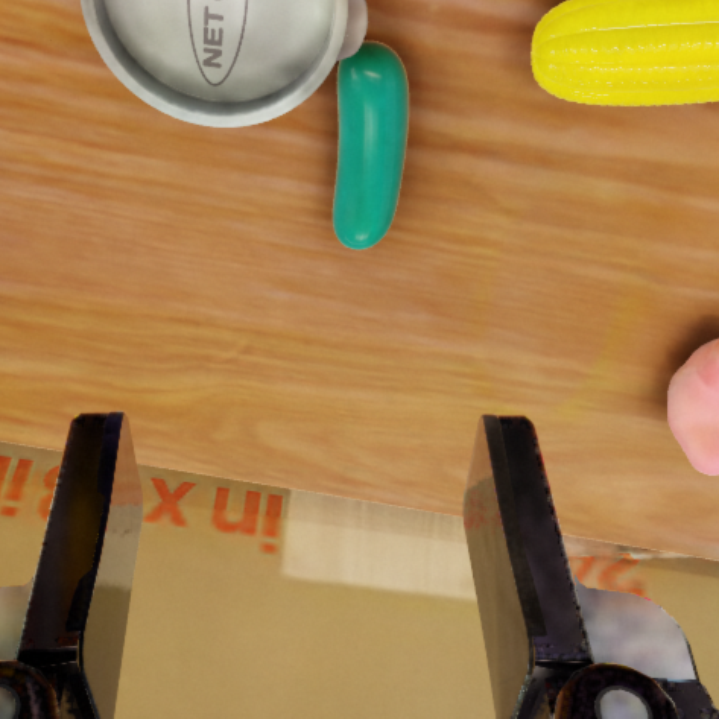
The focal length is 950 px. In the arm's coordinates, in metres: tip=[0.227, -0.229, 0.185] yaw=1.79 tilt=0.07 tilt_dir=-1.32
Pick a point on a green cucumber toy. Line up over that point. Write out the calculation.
Green cucumber toy: pixel (359, 82)
Going straight down, the gripper lands at: (341, 35)
Gap right in the picture ≈ 0.005 m
Gap up in the picture ≈ -0.030 m
Picture right, in the arm's axes = (cos(yaw), sin(yaw)) = (cos(1.79), sin(1.79)) = (-0.217, 0.976)
Picture up, in the arm's axes = (-sin(yaw), cos(yaw)) = (-0.976, -0.217)
Move = gap right · picture right + gap up · picture up = 0.005 · (-0.217, 0.976) + (-0.030) · (-0.976, -0.217) = (0.028, 0.011) m
Goal = tip + move = (0.227, -0.229) + (0.028, 0.011) = (0.255, -0.218) m
Length of the move = √(0.028² + 0.011²) = 0.030 m
Already lined up (within 0.02 m)? 0.030 ≥ 0.02, so no
